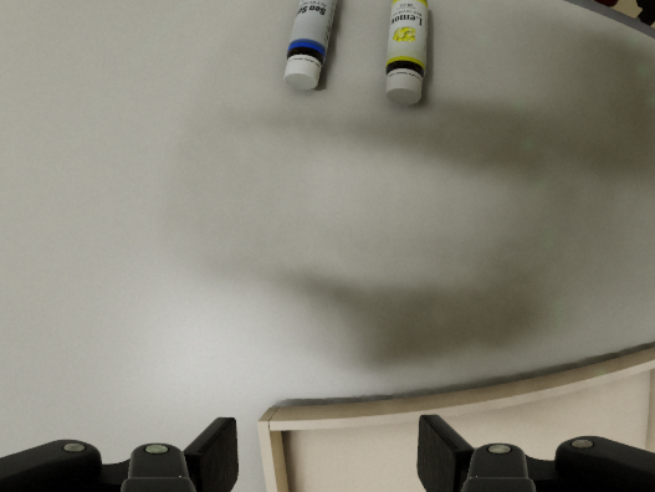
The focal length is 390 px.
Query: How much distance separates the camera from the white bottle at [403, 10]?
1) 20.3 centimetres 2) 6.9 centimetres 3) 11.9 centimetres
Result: 1) 20.3 centimetres
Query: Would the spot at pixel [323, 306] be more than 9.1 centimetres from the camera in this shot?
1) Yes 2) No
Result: 1) Yes
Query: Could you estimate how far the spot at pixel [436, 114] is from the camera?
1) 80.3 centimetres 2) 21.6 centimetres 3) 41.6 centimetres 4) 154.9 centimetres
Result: 2) 21.6 centimetres
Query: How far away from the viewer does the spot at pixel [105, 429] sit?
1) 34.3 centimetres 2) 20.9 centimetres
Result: 2) 20.9 centimetres
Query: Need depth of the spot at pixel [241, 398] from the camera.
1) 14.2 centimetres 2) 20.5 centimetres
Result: 2) 20.5 centimetres
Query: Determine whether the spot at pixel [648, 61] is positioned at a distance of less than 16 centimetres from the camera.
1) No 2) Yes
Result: 1) No
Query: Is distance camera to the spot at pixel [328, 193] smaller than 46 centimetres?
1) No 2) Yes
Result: 2) Yes
